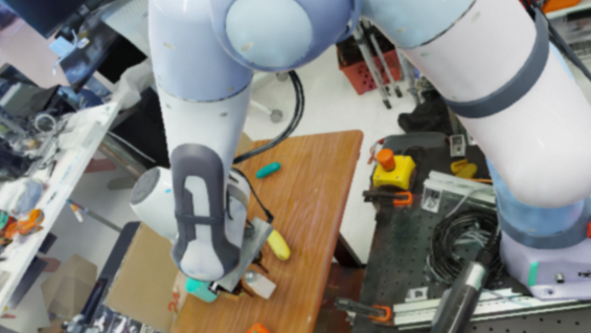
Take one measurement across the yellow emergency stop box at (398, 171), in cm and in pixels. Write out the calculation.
True size: about 9.3 cm
Opposite edges: (376, 168), (416, 175)
Size in the image = sqrt((416 - 376)^2 + (175 - 168)^2) = 41 px
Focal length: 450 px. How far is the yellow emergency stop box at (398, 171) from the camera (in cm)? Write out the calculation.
Depth = focal length * true size / size in the image = 450 * 9.3 / 41 = 102.1 cm
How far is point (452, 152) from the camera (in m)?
1.02
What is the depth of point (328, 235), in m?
0.98
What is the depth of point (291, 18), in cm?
33.6
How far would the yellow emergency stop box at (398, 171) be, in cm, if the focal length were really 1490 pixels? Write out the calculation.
Depth = focal length * true size / size in the image = 1490 * 9.3 / 41 = 338.0 cm
